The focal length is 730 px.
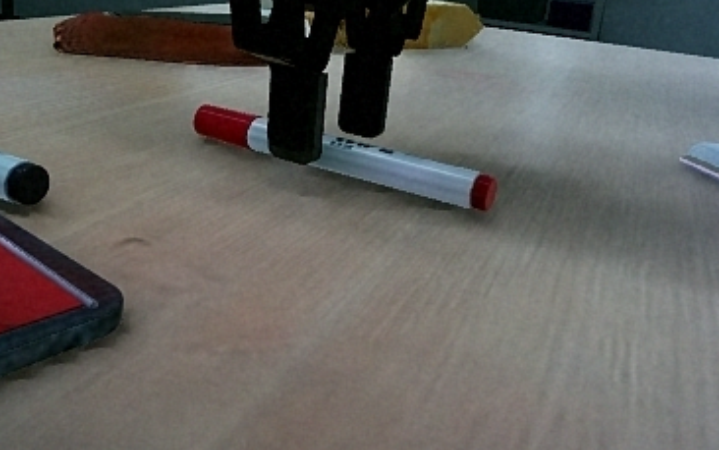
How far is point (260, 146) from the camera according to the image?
0.332 meters

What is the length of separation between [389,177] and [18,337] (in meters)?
0.169

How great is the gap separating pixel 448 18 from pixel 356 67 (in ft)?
1.396

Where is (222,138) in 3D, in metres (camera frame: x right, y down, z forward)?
(-0.064, -0.041, 0.342)

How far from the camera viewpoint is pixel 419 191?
300 mm

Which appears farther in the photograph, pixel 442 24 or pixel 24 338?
pixel 442 24

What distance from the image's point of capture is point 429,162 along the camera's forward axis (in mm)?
299

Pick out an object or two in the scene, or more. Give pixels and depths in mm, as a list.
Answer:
- red capped marker (466, 195): 289 mm

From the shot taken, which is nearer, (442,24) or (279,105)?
(279,105)

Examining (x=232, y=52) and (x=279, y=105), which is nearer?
(x=279, y=105)

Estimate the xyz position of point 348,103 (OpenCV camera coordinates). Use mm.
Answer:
(-5, -58, 341)

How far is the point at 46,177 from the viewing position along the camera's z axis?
0.834 ft

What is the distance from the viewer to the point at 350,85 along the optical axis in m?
0.338

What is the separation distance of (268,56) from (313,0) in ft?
0.098

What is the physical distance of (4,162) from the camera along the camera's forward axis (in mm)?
249

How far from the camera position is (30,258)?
0.654 feet

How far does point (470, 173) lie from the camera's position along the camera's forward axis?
0.291 m

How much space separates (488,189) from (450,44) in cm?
49.1
